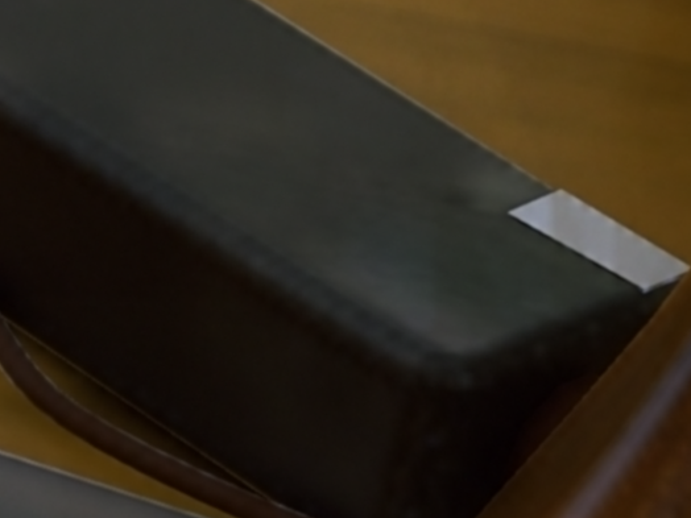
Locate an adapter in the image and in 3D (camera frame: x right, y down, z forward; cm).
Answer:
(140,81), at (-2.4, -2.1, 70.9)

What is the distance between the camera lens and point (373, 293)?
2.213 feet

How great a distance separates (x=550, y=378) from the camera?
2.218 feet

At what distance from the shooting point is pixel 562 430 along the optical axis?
553 mm

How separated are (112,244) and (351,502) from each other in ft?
0.14

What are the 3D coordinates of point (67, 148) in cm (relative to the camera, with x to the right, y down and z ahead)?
(-3.2, -1.3, 69.4)

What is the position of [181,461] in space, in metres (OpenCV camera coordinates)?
(-0.018, 0.023, 0.681)

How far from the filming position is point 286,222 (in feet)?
2.25

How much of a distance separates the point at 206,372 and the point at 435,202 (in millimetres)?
34

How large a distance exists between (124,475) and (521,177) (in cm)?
6.0

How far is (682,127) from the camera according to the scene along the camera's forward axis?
0.79 m

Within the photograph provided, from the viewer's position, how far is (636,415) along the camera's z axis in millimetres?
532

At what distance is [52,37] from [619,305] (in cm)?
7.8

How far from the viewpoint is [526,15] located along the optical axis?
31.84 inches

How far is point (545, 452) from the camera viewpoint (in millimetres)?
553
